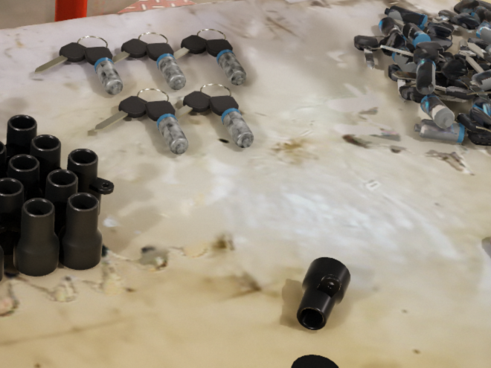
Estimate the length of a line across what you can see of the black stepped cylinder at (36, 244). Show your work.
Actual size ~ 4.6 cm
Opposite edges: (25, 202), (44, 275)
Size in pixels = sqrt((44 - 25)**2 + (275 - 202)**2) = 75 px
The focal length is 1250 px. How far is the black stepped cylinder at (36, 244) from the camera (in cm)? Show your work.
Depth = focal length * actual size / size in pixels = 1250 * 4.6 / 75 = 76.7 cm
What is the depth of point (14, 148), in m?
0.790
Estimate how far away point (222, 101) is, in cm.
90.3
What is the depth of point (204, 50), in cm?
97.0
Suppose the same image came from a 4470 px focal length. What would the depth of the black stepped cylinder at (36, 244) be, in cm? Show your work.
Depth = focal length * actual size / size in pixels = 4470 * 4.6 / 75 = 274.2 cm
